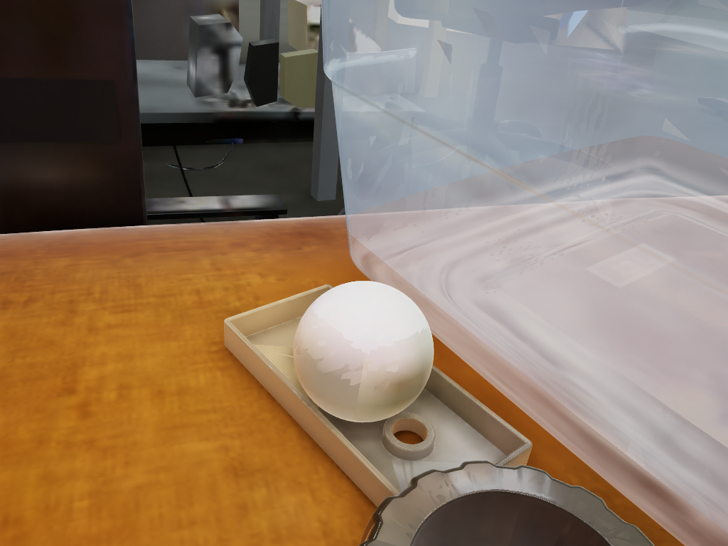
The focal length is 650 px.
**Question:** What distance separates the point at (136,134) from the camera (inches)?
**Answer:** 13.6 inches

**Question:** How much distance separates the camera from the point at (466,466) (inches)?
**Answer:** 5.1 inches

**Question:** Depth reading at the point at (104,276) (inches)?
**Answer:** 9.2 inches

